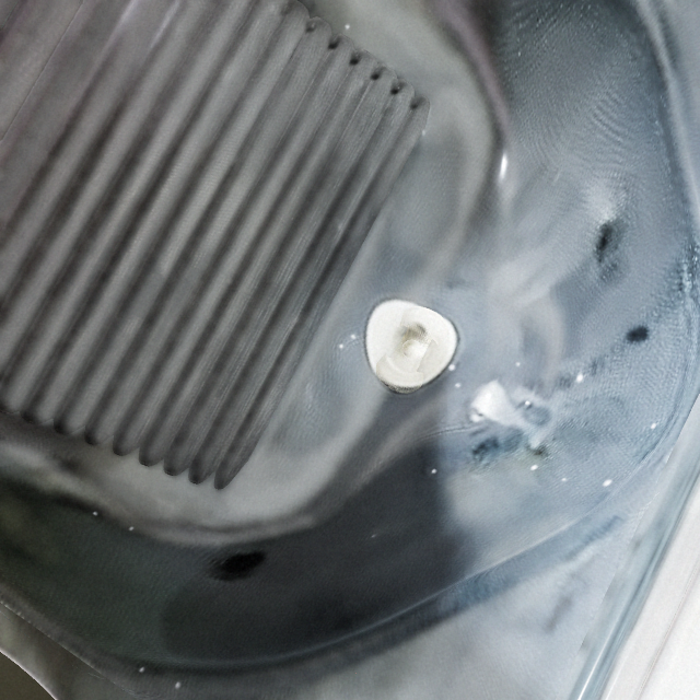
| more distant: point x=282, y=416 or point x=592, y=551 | Point x=282, y=416 |
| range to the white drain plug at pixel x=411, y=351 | 0.404 meters |
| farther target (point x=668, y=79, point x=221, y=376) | Point x=221, y=376 |
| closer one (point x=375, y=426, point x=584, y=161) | Point x=584, y=161 |
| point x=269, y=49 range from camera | 0.382 meters |
